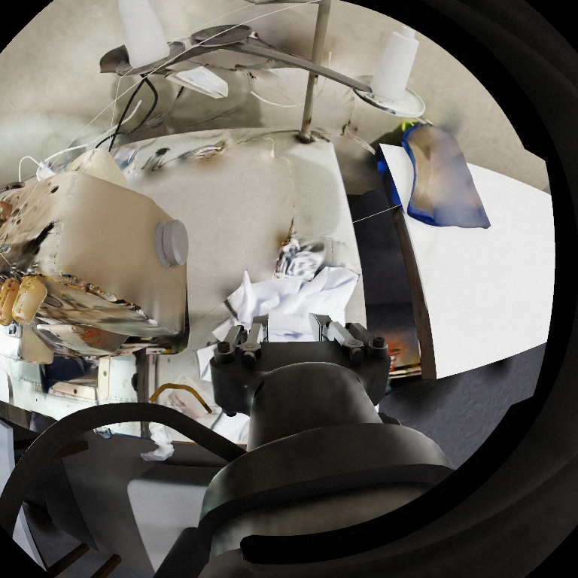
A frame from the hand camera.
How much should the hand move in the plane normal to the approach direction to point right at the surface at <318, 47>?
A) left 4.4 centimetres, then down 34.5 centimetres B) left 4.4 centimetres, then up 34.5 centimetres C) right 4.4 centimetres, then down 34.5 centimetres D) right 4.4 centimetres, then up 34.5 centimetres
D

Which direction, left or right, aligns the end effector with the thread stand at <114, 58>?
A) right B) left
B

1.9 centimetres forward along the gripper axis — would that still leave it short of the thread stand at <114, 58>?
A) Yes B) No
A

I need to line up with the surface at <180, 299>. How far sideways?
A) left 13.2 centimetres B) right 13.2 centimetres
A

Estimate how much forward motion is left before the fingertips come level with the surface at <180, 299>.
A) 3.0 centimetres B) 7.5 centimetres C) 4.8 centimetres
B

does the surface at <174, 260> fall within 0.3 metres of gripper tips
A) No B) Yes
B

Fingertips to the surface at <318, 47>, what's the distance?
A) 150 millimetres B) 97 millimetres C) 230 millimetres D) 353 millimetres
D

